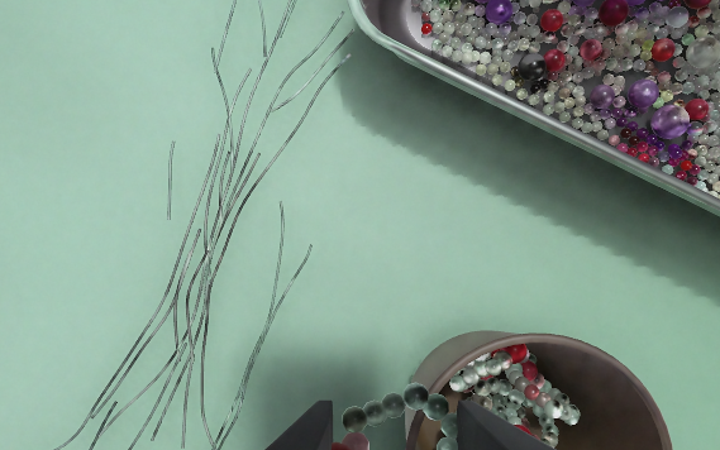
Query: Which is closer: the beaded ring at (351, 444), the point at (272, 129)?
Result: the beaded ring at (351, 444)
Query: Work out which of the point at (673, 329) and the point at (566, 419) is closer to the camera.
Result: the point at (566, 419)
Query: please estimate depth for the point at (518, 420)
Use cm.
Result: about 18.2 centimetres
